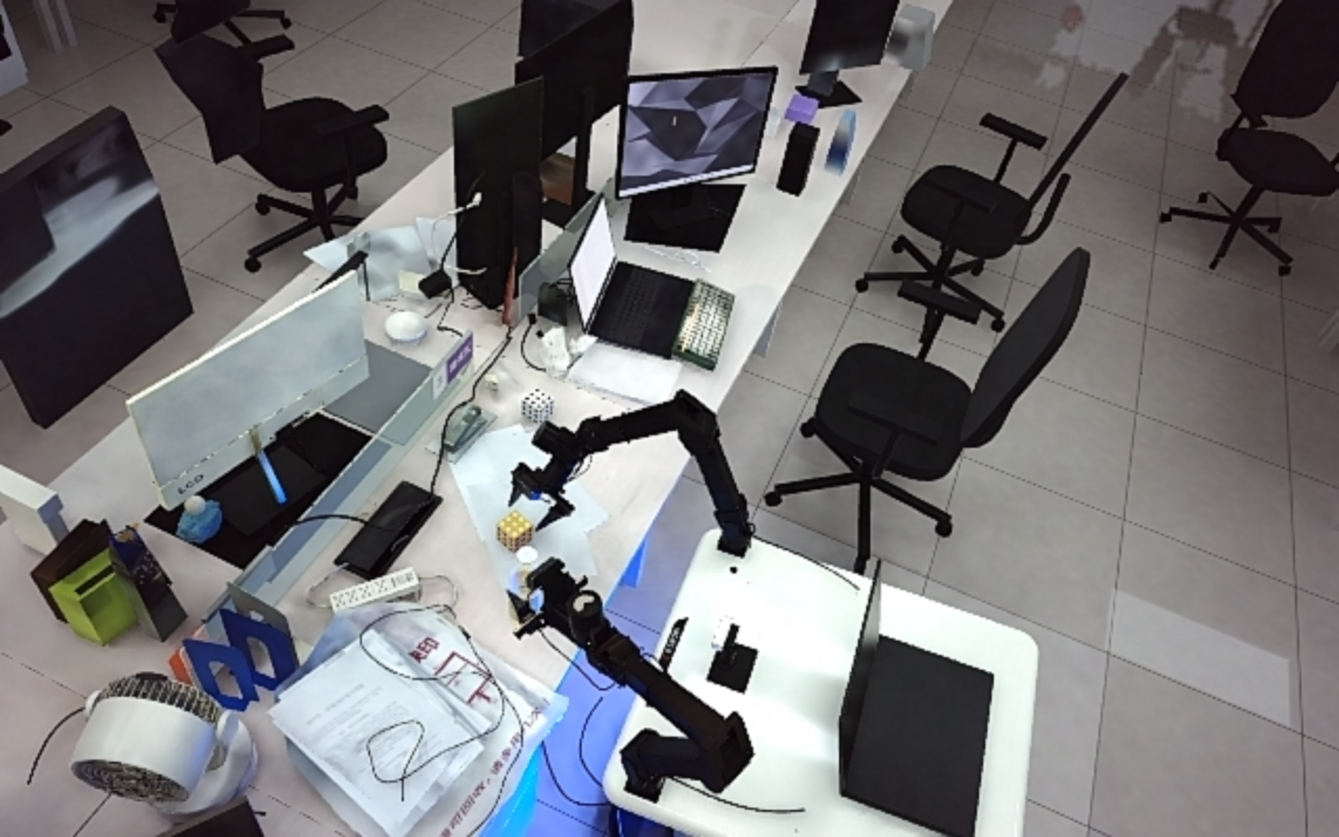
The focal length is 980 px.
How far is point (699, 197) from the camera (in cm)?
319.7
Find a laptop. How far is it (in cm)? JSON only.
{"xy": [925, 739], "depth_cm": 197.9}
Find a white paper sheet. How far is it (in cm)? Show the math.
Position in the image: (480, 459)
Edges: (448, 462), (497, 480)
Span in pixels = sqrt((497 - 448)^2 + (480 - 462)^2) = 52 px
Actual span: about 13.0 cm
Distance = focal length * actual span / span in pixels = 980 * 13.0 / 52 = 245.0 cm
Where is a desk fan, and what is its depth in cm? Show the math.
Position in the image: (199, 771)
Edges: (84, 710), (248, 783)
Span in pixels = sqrt((248 - 84)^2 + (783 - 710)^2) = 180 px
Actual span: about 30.5 cm
Distance = focal length * actual span / span in pixels = 980 * 30.5 / 180 = 166.1 cm
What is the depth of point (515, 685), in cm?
195.6
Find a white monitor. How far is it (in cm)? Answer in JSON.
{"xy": [193, 430], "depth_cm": 191.6}
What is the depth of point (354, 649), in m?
1.896
